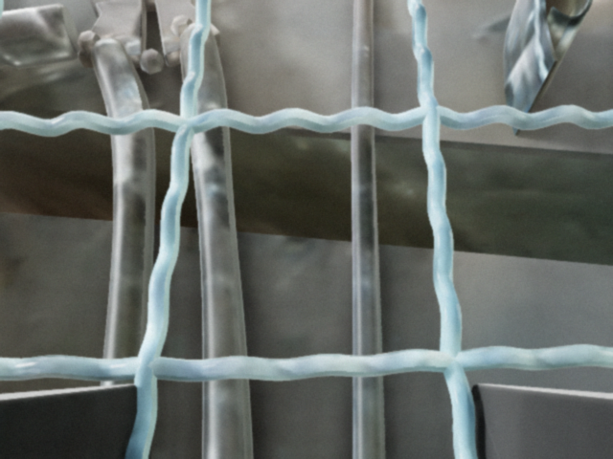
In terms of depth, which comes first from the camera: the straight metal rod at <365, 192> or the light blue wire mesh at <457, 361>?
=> the light blue wire mesh
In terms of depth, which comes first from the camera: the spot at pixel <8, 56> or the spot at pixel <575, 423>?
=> the spot at pixel <575, 423>
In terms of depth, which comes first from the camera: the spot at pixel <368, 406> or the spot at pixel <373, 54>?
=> the spot at pixel <368, 406>
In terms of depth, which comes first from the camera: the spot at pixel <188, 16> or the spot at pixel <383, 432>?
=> the spot at pixel <383, 432>
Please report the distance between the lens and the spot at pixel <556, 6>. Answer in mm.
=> about 265 millimeters
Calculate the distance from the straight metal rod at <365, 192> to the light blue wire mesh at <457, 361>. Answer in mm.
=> about 151 millimeters
